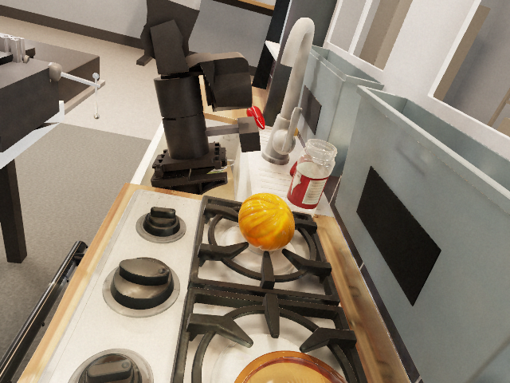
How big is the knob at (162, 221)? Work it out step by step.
Physical size ≈ 3.4 cm
Edge pixels: (142, 221), (179, 221)
Size in pixels = 179 - 142 = 37 px
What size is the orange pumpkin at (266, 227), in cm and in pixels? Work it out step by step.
Physical size ≈ 5.5 cm
Edge pixels: (266, 193), (266, 250)
Size in pixels = 250 - 193 = 57 px
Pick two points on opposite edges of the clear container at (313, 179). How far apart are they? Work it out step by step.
Physical size ≈ 4.1 cm
Edge pixels: (294, 171), (326, 182)
Size in pixels = √((326 - 294)² + (182 - 171)²) = 34 px
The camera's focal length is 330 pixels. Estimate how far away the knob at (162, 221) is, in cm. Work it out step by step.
Depth = focal length · physical size / size in pixels = 330 · 3.4 / 37 = 30.3 cm
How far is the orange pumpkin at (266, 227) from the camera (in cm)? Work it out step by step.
Depth = focal length · physical size / size in pixels = 330 · 5.5 / 57 = 31.8 cm
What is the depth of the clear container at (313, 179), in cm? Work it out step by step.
Depth = focal length · physical size / size in pixels = 330 · 4.1 / 34 = 39.8 cm
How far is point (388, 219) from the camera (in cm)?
26.1
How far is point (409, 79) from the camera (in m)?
0.34
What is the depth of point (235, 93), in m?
0.42
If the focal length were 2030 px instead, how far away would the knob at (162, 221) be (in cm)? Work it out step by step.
Depth = focal length · physical size / size in pixels = 2030 · 3.4 / 37 = 186.5 cm
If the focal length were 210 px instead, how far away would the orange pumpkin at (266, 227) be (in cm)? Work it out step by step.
Depth = focal length · physical size / size in pixels = 210 · 5.5 / 57 = 20.3 cm
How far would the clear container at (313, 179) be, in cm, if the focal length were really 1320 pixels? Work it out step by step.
Depth = focal length · physical size / size in pixels = 1320 · 4.1 / 34 = 159.2 cm
